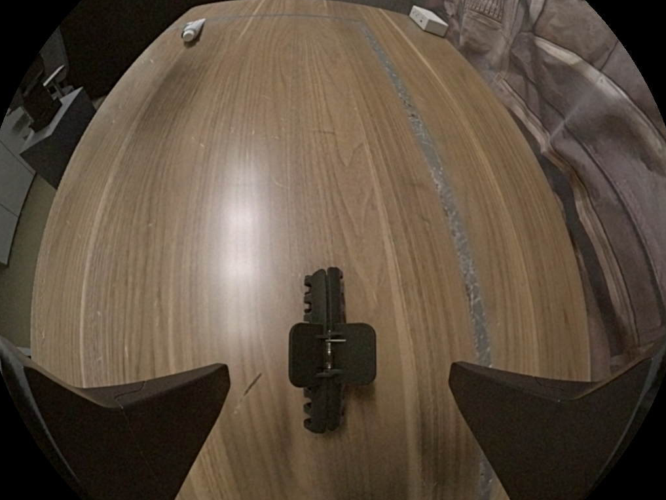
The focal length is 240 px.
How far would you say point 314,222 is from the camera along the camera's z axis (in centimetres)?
19.4

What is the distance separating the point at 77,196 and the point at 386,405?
14.59 inches

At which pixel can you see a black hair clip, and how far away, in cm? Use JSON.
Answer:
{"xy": [338, 350], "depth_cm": 12.6}

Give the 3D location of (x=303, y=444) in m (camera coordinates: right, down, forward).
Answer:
(-0.021, 0.139, 0.135)

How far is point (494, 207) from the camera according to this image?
23.8 centimetres

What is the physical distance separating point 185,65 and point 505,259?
50.5cm

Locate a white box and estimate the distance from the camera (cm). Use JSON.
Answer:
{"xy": [433, 27], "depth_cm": 42.0}

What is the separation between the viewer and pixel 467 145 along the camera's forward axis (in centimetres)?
26.7

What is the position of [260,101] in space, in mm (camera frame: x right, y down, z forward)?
(-82, -169, 235)

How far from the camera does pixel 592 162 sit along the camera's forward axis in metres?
0.191

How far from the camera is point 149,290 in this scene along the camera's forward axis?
153 mm

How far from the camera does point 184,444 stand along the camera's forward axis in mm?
45

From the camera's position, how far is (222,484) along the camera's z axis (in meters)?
0.111

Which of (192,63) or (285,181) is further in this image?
(192,63)

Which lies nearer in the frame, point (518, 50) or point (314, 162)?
point (314, 162)

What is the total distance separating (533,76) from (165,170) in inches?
23.58

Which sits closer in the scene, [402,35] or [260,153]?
[260,153]

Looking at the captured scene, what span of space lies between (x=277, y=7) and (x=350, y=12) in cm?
18.3

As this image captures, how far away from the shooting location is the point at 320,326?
12.9 cm
